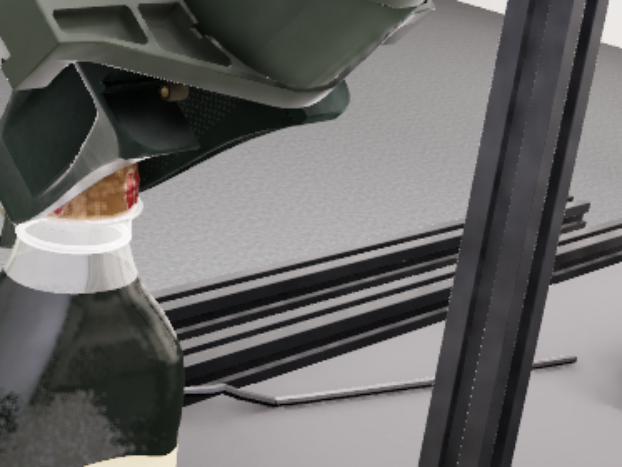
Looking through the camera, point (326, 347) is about 103.6 cm away.
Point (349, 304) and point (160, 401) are 63.3 cm apart.
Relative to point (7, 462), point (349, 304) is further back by 64.9 cm.
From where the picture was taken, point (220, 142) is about 42.1 cm away.
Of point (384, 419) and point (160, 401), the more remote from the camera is point (384, 419).
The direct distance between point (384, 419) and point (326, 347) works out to 10.2 cm.
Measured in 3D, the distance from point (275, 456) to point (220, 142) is 48.4 cm.
